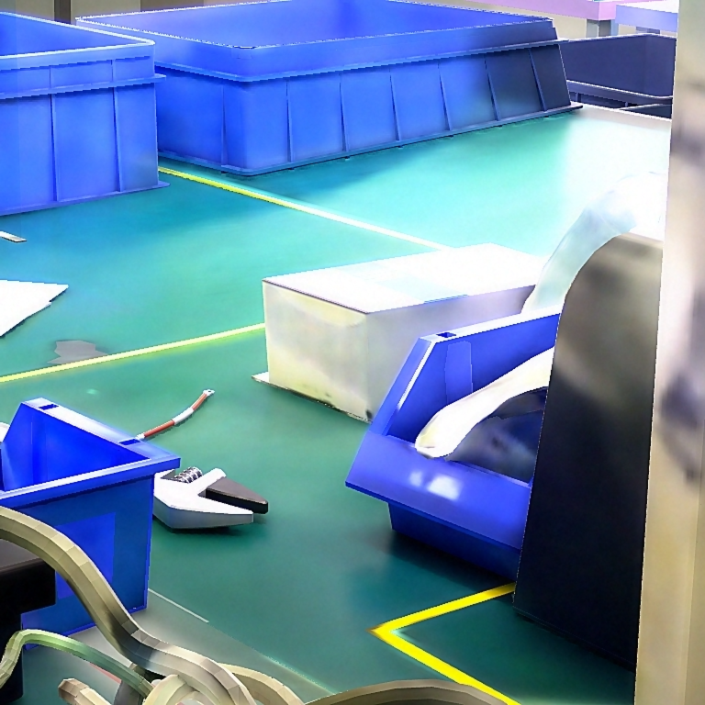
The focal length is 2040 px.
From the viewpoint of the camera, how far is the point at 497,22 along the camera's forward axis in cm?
269.2

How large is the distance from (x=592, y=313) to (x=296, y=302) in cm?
46.5

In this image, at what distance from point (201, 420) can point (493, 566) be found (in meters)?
0.350

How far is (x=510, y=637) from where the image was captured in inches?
45.19

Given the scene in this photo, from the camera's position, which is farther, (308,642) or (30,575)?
(308,642)

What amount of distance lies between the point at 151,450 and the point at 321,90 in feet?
4.174

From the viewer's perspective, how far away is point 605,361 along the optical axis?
1106 millimetres

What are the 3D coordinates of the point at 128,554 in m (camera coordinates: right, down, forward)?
(-0.127, 0.115, 1.157)

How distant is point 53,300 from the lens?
1.844 m

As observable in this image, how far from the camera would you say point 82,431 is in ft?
3.939

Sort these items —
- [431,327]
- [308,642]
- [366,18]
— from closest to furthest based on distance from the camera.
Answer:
[308,642] < [431,327] < [366,18]

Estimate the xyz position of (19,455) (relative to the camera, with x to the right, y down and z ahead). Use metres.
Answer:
(-0.206, 0.064, 1.261)

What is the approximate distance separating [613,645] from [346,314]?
1.489 ft

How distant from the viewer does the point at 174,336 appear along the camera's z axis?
1.736 m

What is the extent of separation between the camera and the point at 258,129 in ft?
7.645

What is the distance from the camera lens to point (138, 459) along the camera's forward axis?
116.0cm

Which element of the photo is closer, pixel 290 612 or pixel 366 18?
pixel 290 612
